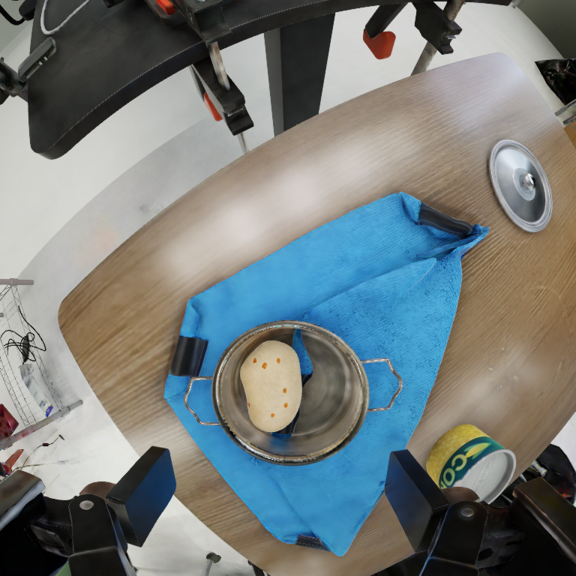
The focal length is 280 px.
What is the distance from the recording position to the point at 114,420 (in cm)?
20.0

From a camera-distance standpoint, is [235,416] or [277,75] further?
[277,75]

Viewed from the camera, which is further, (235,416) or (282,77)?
(282,77)

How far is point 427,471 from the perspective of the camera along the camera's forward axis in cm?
19.7

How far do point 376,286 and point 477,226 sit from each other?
98 millimetres

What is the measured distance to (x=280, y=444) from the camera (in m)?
0.181

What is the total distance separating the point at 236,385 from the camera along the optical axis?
0.638 ft

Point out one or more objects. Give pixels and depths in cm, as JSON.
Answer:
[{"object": "silver pot lid", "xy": [531, 192], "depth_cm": 19.8}, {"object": "potato", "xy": [263, 375], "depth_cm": 16.1}, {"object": "tin can", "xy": [454, 449], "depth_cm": 17.5}]

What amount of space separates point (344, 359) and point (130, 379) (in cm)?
17.2

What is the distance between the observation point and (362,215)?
0.198 metres

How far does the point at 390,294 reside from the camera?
0.184 meters

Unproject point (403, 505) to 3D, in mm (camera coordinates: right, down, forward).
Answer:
(39, 73, 69)

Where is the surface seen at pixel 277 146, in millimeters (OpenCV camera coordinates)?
(-9, -111, 201)

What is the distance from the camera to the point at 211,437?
199 mm

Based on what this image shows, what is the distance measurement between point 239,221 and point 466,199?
193 mm

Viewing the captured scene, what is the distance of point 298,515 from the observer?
196 mm

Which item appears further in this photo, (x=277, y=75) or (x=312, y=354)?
(x=277, y=75)

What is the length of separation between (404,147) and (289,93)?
24.5 centimetres
